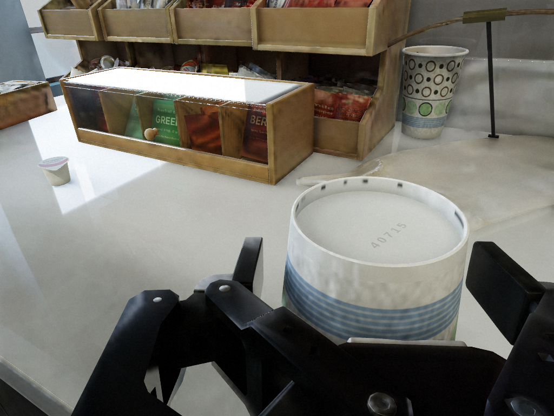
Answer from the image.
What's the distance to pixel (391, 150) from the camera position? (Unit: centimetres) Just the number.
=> 52.8
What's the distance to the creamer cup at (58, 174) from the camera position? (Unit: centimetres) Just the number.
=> 44.9
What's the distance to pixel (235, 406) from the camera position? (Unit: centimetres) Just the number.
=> 20.8
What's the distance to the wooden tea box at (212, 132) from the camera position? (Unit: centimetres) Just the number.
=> 45.1
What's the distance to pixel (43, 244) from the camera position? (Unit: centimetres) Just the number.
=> 35.1
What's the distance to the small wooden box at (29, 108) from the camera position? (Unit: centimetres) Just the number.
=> 70.8
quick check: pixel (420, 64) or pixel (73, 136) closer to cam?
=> pixel (420, 64)
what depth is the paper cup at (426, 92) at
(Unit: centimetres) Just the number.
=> 52.4
